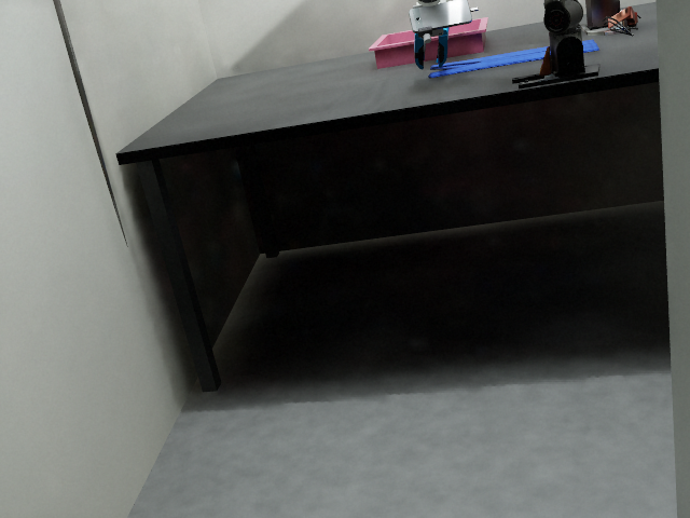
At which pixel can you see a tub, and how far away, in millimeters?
[402, 54], 2457 millimeters

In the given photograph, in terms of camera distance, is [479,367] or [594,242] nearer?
[479,367]

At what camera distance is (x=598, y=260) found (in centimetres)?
260.1

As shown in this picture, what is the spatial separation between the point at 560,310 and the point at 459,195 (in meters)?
0.850

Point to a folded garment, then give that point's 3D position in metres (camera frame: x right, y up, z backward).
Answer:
(473, 66), at (0.349, 0.522, -2.162)

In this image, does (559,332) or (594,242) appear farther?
(594,242)

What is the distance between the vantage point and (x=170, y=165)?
94.14 inches

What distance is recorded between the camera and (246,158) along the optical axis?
9.990 feet

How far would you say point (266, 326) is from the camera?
102.73 inches

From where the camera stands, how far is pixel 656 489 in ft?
5.174

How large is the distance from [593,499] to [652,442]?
22.3 cm

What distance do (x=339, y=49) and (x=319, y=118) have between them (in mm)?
1046

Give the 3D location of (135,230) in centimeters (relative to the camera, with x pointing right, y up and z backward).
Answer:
(-54.5, 7.4, -207.1)

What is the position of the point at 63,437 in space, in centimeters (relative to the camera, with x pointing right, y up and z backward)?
(-56.2, -35.6, -158.9)

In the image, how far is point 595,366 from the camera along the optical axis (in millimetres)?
2026

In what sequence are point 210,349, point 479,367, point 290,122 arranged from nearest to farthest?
point 290,122 < point 479,367 < point 210,349

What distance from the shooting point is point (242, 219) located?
307.0cm

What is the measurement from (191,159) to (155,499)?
1145 millimetres

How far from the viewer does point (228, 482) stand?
1.860 m
